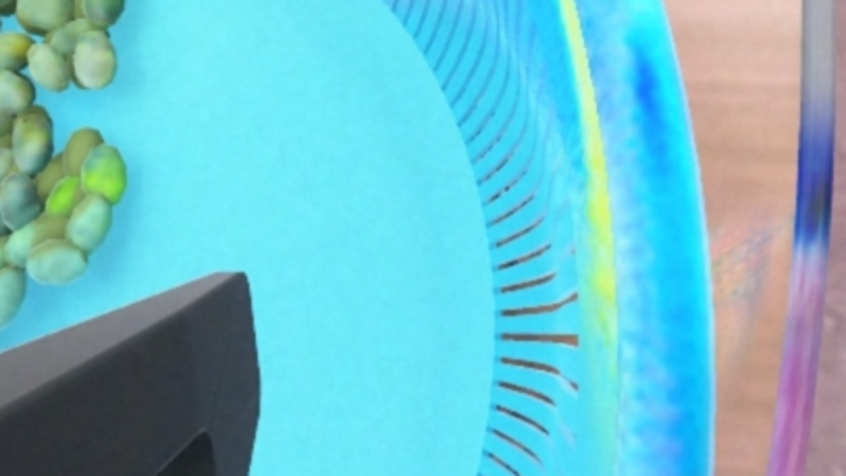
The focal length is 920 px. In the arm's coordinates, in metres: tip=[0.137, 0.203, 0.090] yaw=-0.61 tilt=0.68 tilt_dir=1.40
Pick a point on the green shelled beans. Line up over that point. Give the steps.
Green shelled beans: pixel (7, 175)
Spot straight below the gripper: (583, 333)
Gap right in the picture: about -0.147 m
Gap up in the picture: about 0.035 m
Picture right, in the arm's axes = (cos(yaw), sin(yaw)) = (cos(-0.61), sin(-0.61)) = (0.820, -0.573)
Picture up, in the arm's axes = (-sin(yaw), cos(yaw)) = (0.573, 0.820)
Move = gap right * picture right + gap up * picture up = -0.147 * (0.820, -0.573) + 0.035 * (0.573, 0.820) = (-0.100, 0.113) m
Target = tip + move = (0.137, 0.203) + (-0.100, 0.113) = (0.037, 0.316) m
Length of the move = sqrt((-0.100)^2 + 0.113^2) = 0.151 m
Already lined up (within 0.02 m)? 0.151 >= 0.02, so no
